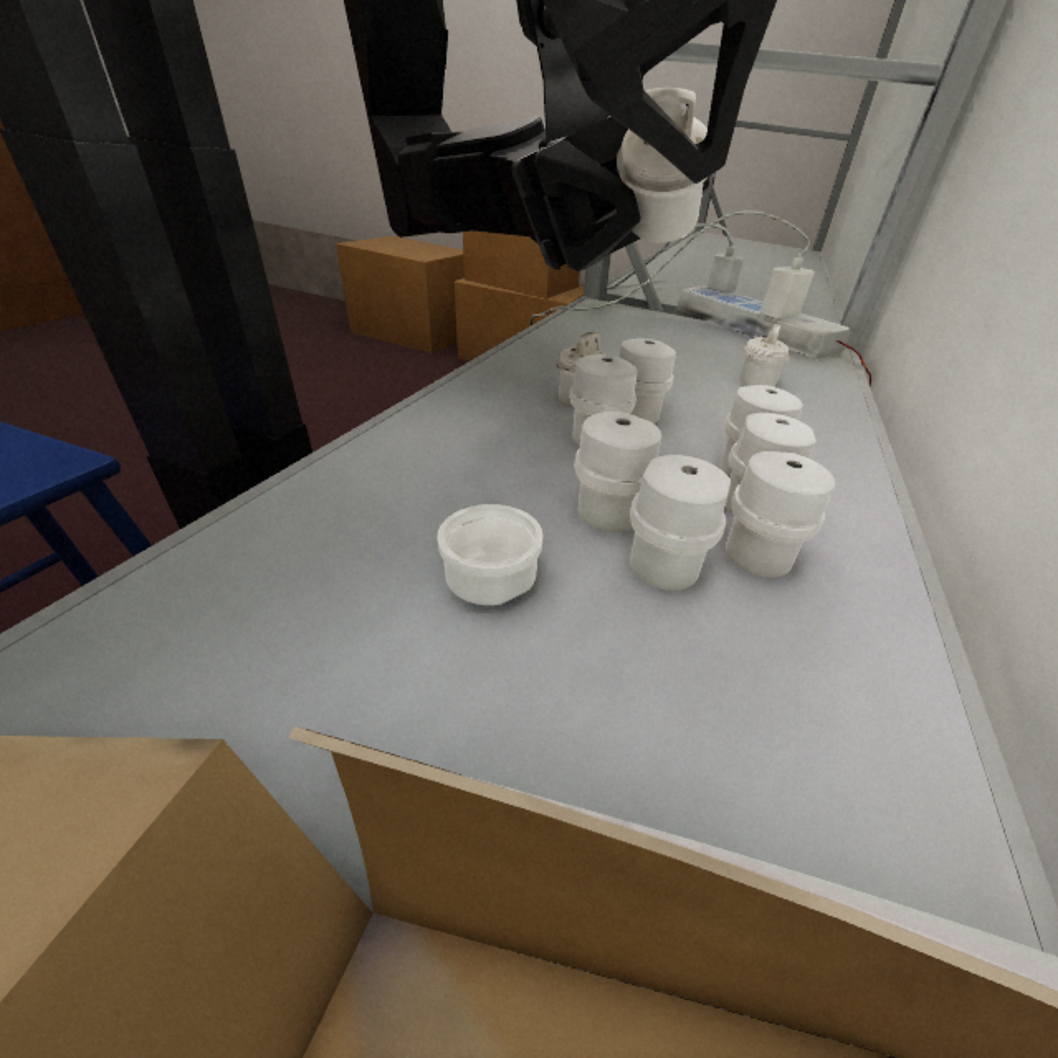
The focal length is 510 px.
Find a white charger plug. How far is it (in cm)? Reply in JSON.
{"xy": [776, 303], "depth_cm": 66.7}
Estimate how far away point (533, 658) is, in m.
0.23
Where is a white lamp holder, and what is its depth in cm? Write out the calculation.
Pixel: (781, 488)
Opposite edges: (742, 480), (824, 508)
Size in the image = √((824 − 742)² + (508 − 480)²) = 87 px
Physical size ≈ 4.4 cm
Distance from the camera = focal length × physical size ÷ size in the image = 510 × 4.4 ÷ 87 = 25.8 cm
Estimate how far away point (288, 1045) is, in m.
0.12
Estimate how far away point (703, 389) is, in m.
0.53
